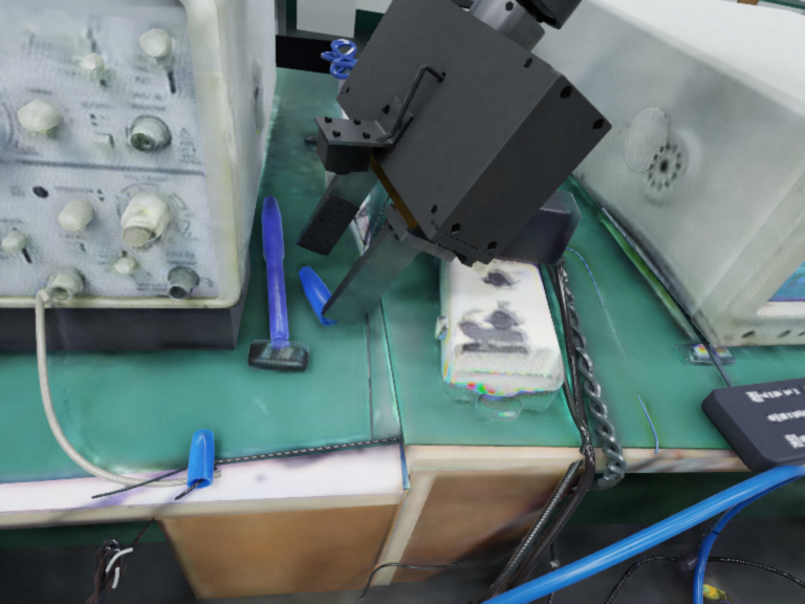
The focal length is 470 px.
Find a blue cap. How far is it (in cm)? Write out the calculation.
Pixel: (202, 458)
Endpoints: (200, 429), (200, 488)
Size in pixels = 488 - 429 = 59 px
Physical size ~ 2.6 cm
Depth = focal length * physical size / size in pixels = 470 * 2.6 / 59 = 20.7 cm
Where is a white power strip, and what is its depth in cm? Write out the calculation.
Pixel: (487, 319)
Endpoints: (441, 343), (554, 329)
Size in pixels = sqrt((554 - 441)**2 + (343 - 329)**2) = 114 px
Physical size ~ 6.4 cm
Depth = focal length * physical size / size in pixels = 470 * 6.4 / 114 = 26.4 cm
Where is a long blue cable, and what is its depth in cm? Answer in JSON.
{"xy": [626, 545], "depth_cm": 19.8}
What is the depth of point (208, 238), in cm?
22.2
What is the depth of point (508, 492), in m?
0.267
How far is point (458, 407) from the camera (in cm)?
25.7
